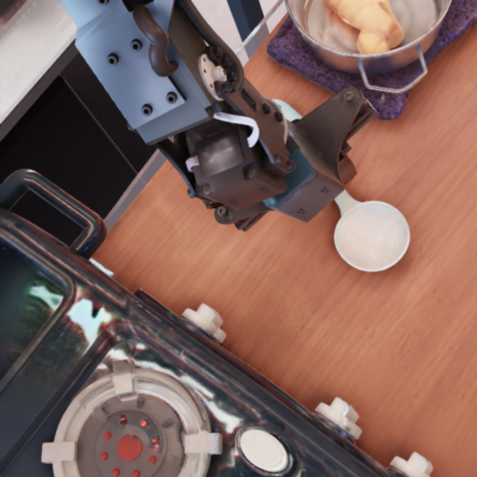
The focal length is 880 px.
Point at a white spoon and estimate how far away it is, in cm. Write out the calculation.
Pixel: (362, 238)
Edges: (336, 224), (407, 247)
Span in the image = √((407 - 336)² + (247 - 224)²) = 75 px
Real span ≈ 4.3 cm
Distance from the camera = focal length · real span / span in the image = 880 · 4.3 / 75 = 50.5 cm
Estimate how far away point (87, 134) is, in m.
0.88
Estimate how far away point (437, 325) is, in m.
0.49
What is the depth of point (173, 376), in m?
0.45
